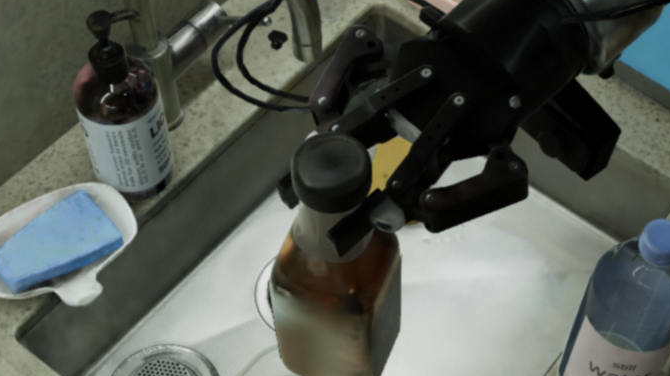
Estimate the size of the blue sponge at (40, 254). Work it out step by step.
Actual span ≈ 10.7 cm
Edges: (1, 279), (105, 214)
Span in the image = √((105 − 1)² + (279 − 214)²) = 123 px
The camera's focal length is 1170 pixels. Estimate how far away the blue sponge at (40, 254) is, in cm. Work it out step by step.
Depth = focal length × actual span / span in the image = 1170 × 10.7 / 123 = 101.8 cm
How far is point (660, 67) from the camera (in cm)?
118.0
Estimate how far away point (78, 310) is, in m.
1.10
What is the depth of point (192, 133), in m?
1.16
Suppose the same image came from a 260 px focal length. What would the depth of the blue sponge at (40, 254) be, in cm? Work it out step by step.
Depth = focal length × actual span / span in the image = 260 × 10.7 / 123 = 22.6 cm
